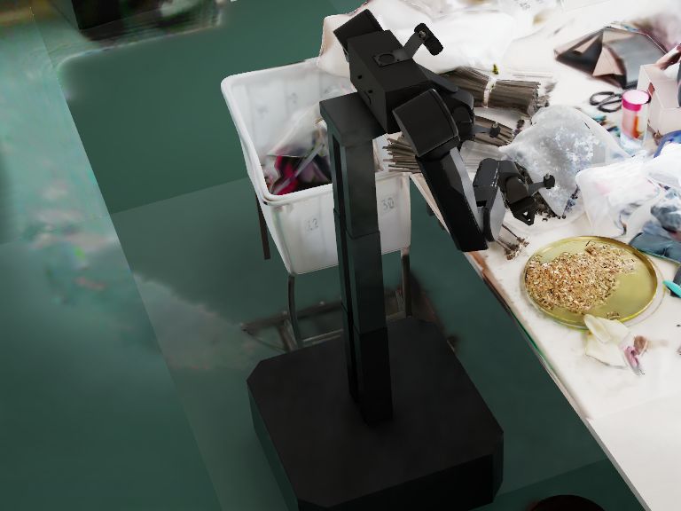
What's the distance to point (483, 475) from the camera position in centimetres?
362 centimeters, roughly.
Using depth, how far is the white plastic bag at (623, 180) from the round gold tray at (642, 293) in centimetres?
Roughly 37 centimeters.
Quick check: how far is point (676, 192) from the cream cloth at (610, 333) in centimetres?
It comes to 49 centimeters.
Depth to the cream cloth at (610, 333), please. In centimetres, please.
The cream cloth at (610, 333) sits about 317 centimeters away.
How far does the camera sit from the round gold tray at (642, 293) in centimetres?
Around 329 centimeters.
